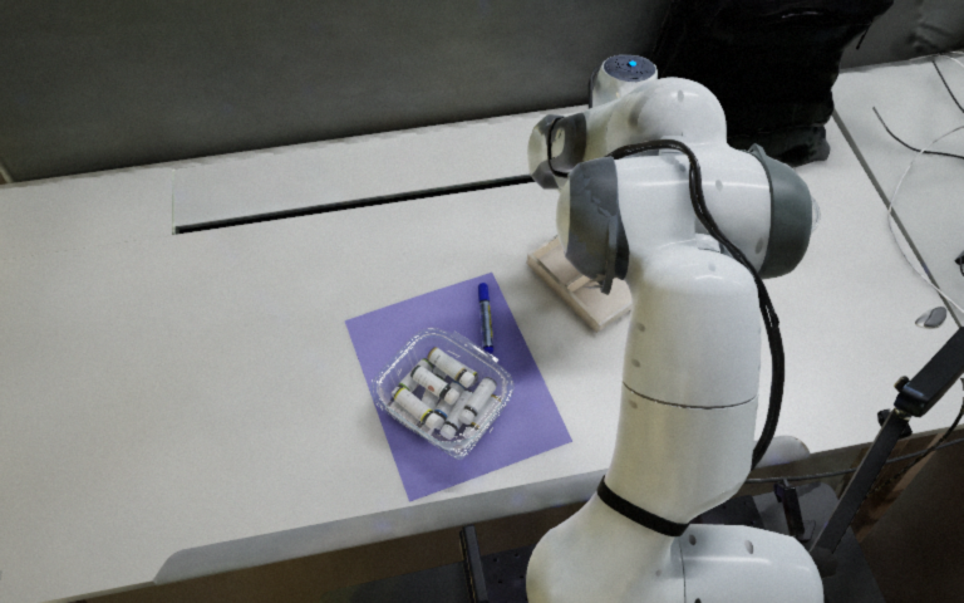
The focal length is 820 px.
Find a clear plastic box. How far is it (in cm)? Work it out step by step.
Position in the image: (475, 393)
Edge pixels: (395, 352), (493, 422)
Span in pixels = √((493 - 395)² + (422 - 352)²) = 120 px
Physical span ≈ 18.5 cm
Depth = focal length · physical span / span in pixels = 820 · 18.5 / 120 = 126.4 cm
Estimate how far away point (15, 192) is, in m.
1.49
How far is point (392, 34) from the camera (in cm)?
139.4
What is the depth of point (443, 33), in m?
1.41
